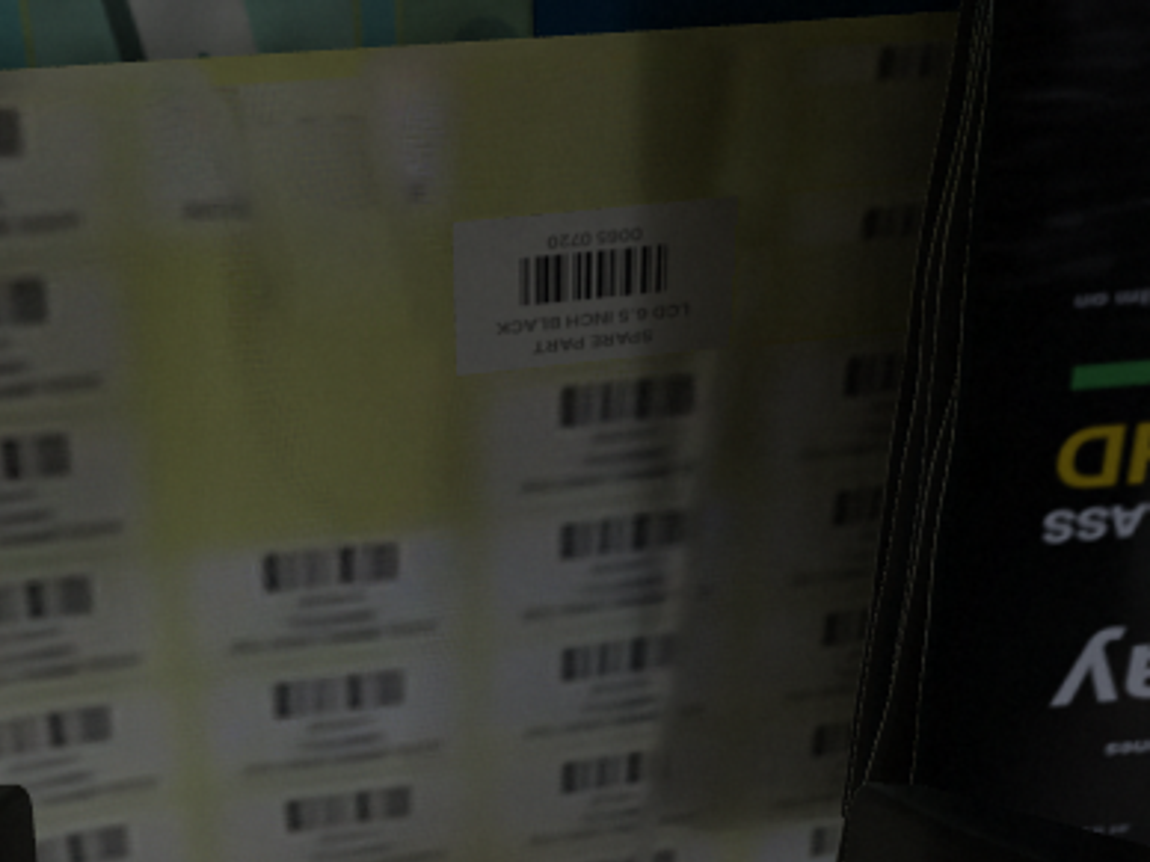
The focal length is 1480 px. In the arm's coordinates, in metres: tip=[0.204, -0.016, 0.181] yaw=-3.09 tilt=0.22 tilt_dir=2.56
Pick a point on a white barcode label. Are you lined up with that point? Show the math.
White barcode label: at (558, 318)
Where the gripper would land: (275, 326)
Error right in the picture ≈ 0.038 m
Error up in the picture ≈ -0.001 m
Picture right, in the arm's axes = (cos(yaw), sin(yaw)) = (cos(-3.09), sin(-3.09)) = (-0.999, -0.052)
Picture up, in the arm's axes = (-sin(yaw), cos(yaw)) = (0.052, -0.999)
Move = error right * picture right + error up * picture up = 0.038 * (-0.999, -0.052) + (-0.001) * (0.052, -0.999) = (-0.038, -0.001) m
Target = tip + move = (0.204, -0.016) + (-0.038, -0.001) = (0.166, -0.017) m
Length of the move = sqrt((-0.038)^2 + (-0.001)^2) = 0.038 m
Lined up (within 0.02 m)? 0.038 >= 0.02, so no
